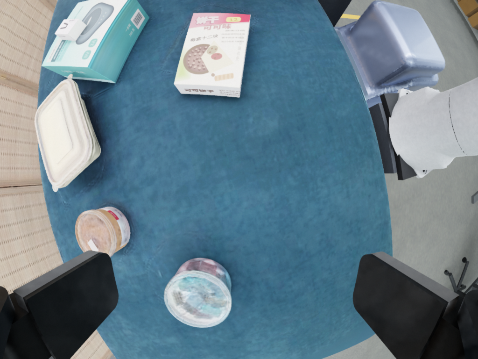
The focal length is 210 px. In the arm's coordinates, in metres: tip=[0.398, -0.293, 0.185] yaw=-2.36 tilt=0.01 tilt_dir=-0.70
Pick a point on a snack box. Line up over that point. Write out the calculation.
Snack box: pixel (217, 45)
Where the gripper would land: (238, 197)
Offset right in the image ≈ -0.031 m
Offset up in the image ≈ 0.239 m
Image right, in the arm's axes = (cos(yaw), sin(yaw)) = (cos(-2.36), sin(-2.36)) = (-0.710, -0.704)
Image up, in the arm's axes = (-sin(yaw), cos(yaw)) = (0.704, -0.710)
Move = offset right × image right + offset up × image up = -0.031 × (-0.710, -0.704) + 0.239 × (0.704, -0.710) = (0.190, -0.148) m
Goal = tip + move = (0.398, -0.293) + (0.190, -0.148) = (0.588, -0.441) m
Length of the move = √(0.190² + (-0.148)²) = 0.241 m
Lined up already (within 0.02 m)? 0.241 ≥ 0.02, so no
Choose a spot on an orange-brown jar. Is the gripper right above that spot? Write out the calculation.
Orange-brown jar: pixel (120, 220)
Where the gripper would land: (238, 197)
Offset right in the image ≈ -0.196 m
Offset up in the image ≈ -0.038 m
Image right, in the arm's axes = (cos(yaw), sin(yaw)) = (cos(-2.36), sin(-2.36)) = (-0.710, -0.704)
Image up, in the arm's axes = (-sin(yaw), cos(yaw)) = (0.704, -0.710)
Move = offset right × image right + offset up × image up = -0.196 × (-0.710, -0.704) + (-0.038) × (0.704, -0.710) = (0.112, 0.165) m
Goal = tip + move = (0.398, -0.293) + (0.112, 0.165) = (0.510, -0.128) m
Length of the move = √(0.112² + 0.165²) = 0.199 m
Lined up (within 0.02 m)? 0.199 ≥ 0.02, so no
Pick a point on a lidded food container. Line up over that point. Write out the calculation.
Lidded food container: pixel (96, 154)
Where the gripper would land: (238, 197)
Offset right in the image ≈ -0.249 m
Offset up in the image ≈ 0.074 m
Image right, in the arm's axes = (cos(yaw), sin(yaw)) = (cos(-2.36), sin(-2.36)) = (-0.710, -0.704)
Image up, in the arm's axes = (-sin(yaw), cos(yaw)) = (0.704, -0.710)
Move = offset right × image right + offset up × image up = -0.249 × (-0.710, -0.704) + 0.074 × (0.704, -0.710) = (0.229, 0.123) m
Goal = tip + move = (0.398, -0.293) + (0.229, 0.123) = (0.627, -0.170) m
Length of the move = √(0.229² + 0.123²) = 0.260 m
Lined up already (within 0.02 m)? 0.260 ≥ 0.02, so no
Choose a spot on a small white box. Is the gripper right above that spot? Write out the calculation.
Small white box: pixel (74, 26)
Where the gripper would land: (238, 197)
Offset right in the image ≈ -0.289 m
Offset up in the image ≈ 0.302 m
Image right, in the arm's axes = (cos(yaw), sin(yaw)) = (cos(-2.36), sin(-2.36)) = (-0.710, -0.704)
Image up, in the arm's axes = (-sin(yaw), cos(yaw)) = (0.704, -0.710)
Move = offset right × image right + offset up × image up = -0.289 × (-0.710, -0.704) + 0.302 × (0.704, -0.710) = (0.418, -0.011) m
Goal = tip + move = (0.398, -0.293) + (0.418, -0.011) = (0.816, -0.304) m
Length of the move = √(0.418² + (-0.011)²) = 0.418 m
Lined up (within 0.02 m)? 0.418 ≥ 0.02, so no
